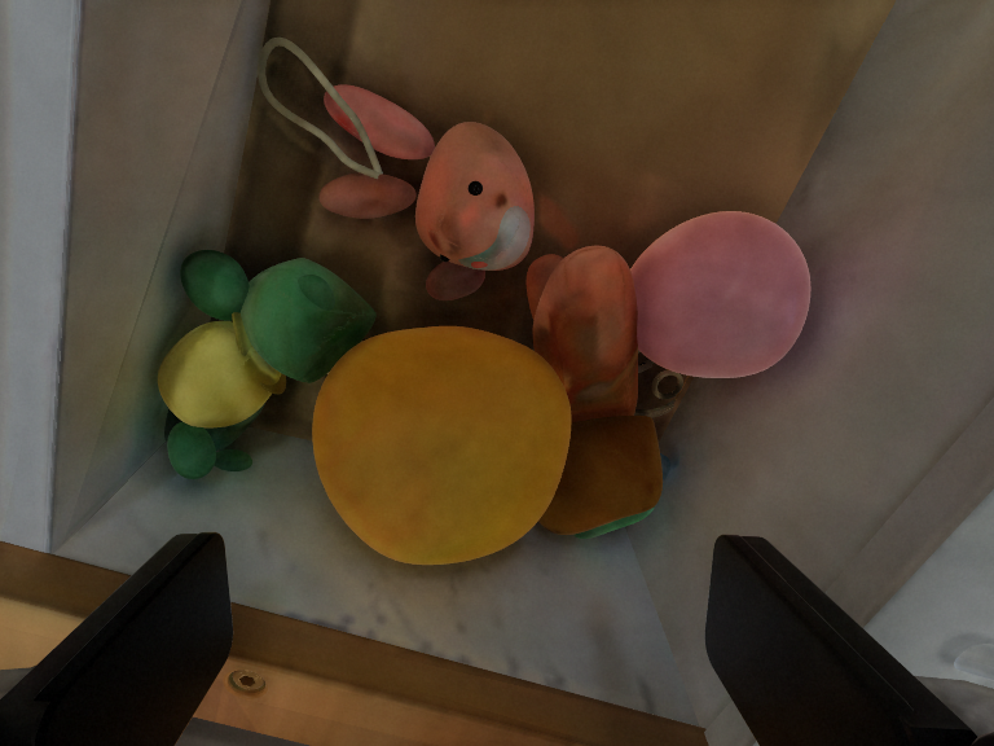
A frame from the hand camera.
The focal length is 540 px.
Query: is the yellow rounded toy at (x=386, y=424) thinner than 100 millimetres across
Result: yes
Query: Camera distance of the yellow rounded toy at (x=386, y=424)? Tell me briefly.
Result: About 115 millimetres from the camera.
Query: What distance is the green plush at (x=295, y=314) from the camera at? Answer in a sentence.
Result: I'd estimate 123 millimetres.
